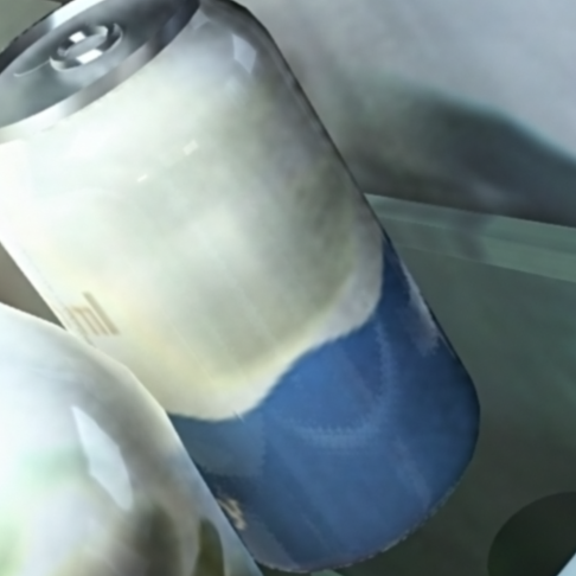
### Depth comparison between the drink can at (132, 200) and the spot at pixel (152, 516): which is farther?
I'd go with the drink can at (132, 200).

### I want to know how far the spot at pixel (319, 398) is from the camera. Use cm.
It's about 26.0 cm away.

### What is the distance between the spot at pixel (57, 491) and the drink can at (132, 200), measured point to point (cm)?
Approximately 6.3 cm.

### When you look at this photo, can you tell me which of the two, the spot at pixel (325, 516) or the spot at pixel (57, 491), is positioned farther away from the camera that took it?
It's the spot at pixel (325, 516).

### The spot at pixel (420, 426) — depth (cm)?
Depth: 27.4 cm.

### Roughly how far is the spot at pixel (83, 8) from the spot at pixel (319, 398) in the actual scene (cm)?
Estimated: 9.3 cm.

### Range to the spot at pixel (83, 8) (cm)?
That's 27.4 cm.

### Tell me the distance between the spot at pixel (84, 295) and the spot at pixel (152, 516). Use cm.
Looks like 6.4 cm.

